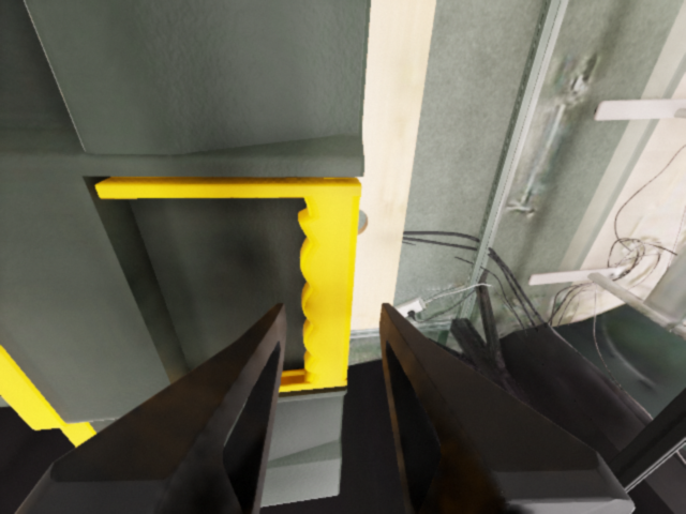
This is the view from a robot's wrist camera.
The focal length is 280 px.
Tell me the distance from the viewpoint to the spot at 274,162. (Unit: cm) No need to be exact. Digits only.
9
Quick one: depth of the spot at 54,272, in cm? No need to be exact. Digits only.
10
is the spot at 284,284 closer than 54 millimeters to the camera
no
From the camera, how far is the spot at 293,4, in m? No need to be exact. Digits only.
0.07
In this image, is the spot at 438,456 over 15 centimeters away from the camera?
no
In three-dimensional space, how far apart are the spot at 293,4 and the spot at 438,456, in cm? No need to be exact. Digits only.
13
